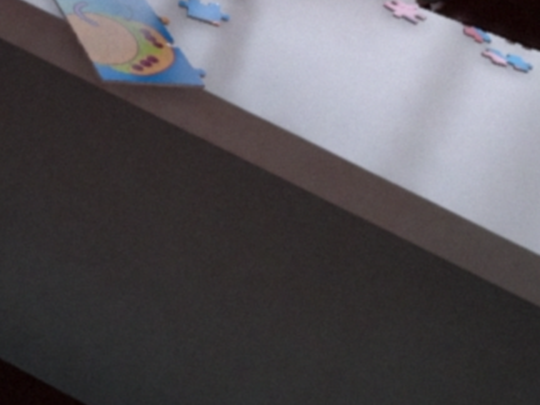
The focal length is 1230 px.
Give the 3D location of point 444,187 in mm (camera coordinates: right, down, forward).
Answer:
(70, -6, 494)

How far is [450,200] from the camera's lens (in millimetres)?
487

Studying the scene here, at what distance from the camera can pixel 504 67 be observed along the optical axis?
0.618 meters

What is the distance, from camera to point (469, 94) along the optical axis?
1.892 ft

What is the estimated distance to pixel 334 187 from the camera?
0.493 m

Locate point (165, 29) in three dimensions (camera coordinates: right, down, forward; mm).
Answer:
(-44, -73, 518)

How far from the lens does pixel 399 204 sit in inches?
19.17

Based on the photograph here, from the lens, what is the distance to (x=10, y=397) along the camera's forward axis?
53.7cm

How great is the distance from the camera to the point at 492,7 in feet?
0.894

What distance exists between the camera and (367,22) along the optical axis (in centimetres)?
60.4

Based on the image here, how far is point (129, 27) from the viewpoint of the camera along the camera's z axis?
1.664 feet
